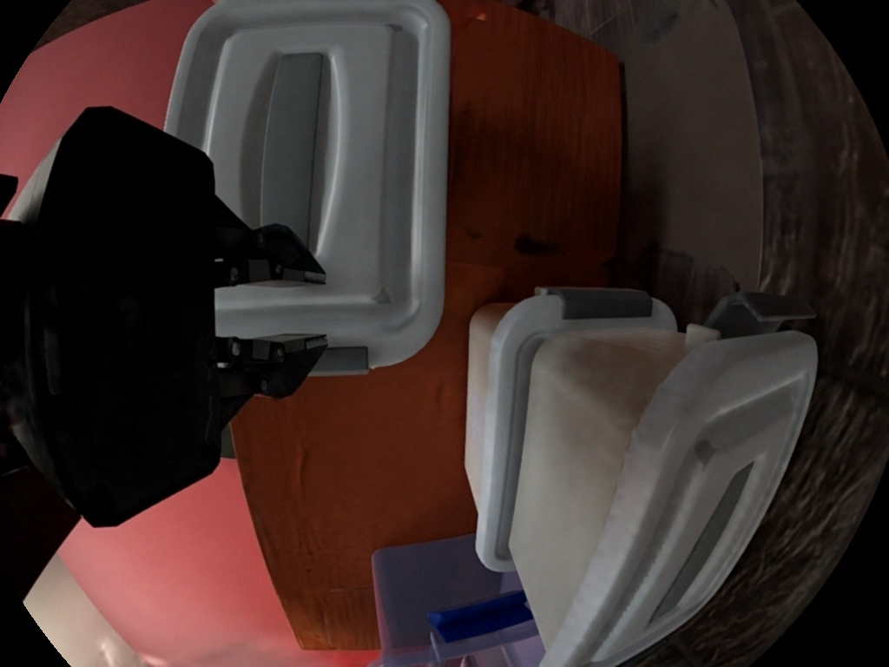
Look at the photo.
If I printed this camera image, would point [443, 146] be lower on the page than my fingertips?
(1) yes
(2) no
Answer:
(2)
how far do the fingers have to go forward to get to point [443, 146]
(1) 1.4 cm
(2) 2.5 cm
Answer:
(2)
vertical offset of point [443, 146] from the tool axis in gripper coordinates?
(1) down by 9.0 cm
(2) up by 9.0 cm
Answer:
(2)
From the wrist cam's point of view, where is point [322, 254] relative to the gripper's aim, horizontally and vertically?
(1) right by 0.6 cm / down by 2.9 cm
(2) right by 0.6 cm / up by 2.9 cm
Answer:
(2)
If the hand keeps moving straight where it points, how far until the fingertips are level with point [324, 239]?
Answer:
1.1 cm
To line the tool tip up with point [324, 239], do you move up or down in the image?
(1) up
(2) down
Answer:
(1)
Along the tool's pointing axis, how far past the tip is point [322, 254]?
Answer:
1.1 cm
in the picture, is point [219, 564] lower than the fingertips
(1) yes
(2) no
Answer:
(1)
